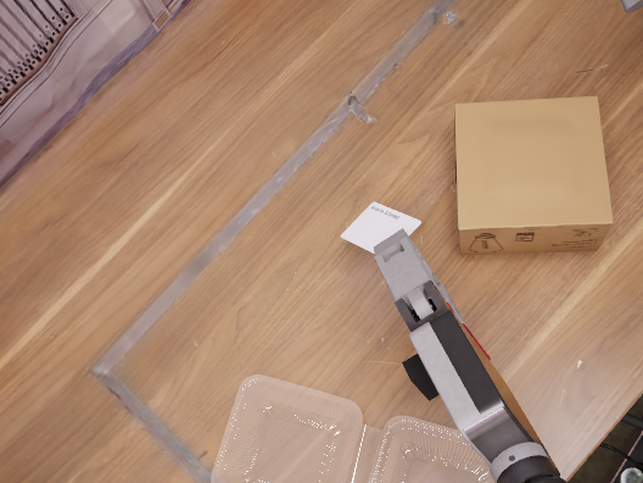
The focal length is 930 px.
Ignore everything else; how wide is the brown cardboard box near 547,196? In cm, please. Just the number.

15.7

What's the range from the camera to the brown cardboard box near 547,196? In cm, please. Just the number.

98.0

